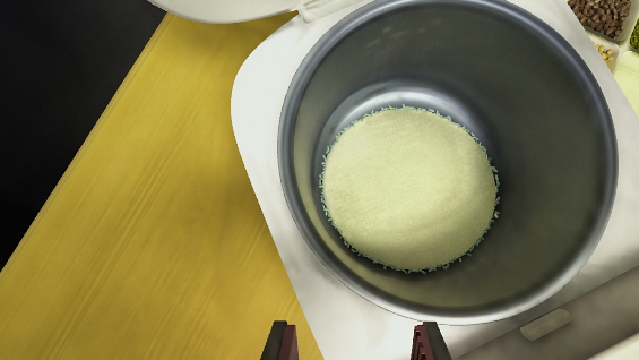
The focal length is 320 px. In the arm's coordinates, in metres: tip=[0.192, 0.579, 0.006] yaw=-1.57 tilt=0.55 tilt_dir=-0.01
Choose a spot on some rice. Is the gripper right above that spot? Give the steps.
Rice: at (387, 212)
Spot straight below the gripper: (349, 296)
Error right in the image ~ 0.036 m
Error up in the image ~ 0.056 m
Image right, in the arm's axes = (cos(yaw), sin(yaw)) = (cos(-1.57), sin(-1.57)) = (0.001, -1.000)
Image up, in the arm's axes = (-sin(yaw), cos(yaw)) = (1.000, 0.001)
Move = error right * image right + error up * image up = 0.036 * (0.001, -1.000) + 0.056 * (1.000, 0.001) = (0.056, -0.036) m
New position = tip + move = (0.192, 0.579) + (0.056, -0.036) = (0.248, 0.543) m
Length of the move = sqrt(0.056**2 + (-0.036)**2) = 0.067 m
Lined up (within 0.02 m)? 0.067 >= 0.02, so no
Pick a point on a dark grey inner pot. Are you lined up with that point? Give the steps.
Dark grey inner pot: at (520, 122)
Spot straight below the gripper: (349, 296)
Error right in the image ~ 0.144 m
Error up in the image ~ 0.129 m
Image right, in the arm's axes = (cos(yaw), sin(yaw)) = (cos(-1.57), sin(-1.57)) = (0.001, -1.000)
Image up, in the arm's axes = (-sin(yaw), cos(yaw)) = (1.000, 0.001)
Move = error right * image right + error up * image up = 0.144 * (0.001, -1.000) + 0.129 * (1.000, 0.001) = (0.129, -0.144) m
New position = tip + move = (0.192, 0.579) + (0.129, -0.144) = (0.321, 0.435) m
Length of the move = sqrt(0.129**2 + (-0.144)**2) = 0.193 m
Lined up (within 0.02 m)? 0.193 >= 0.02, so no
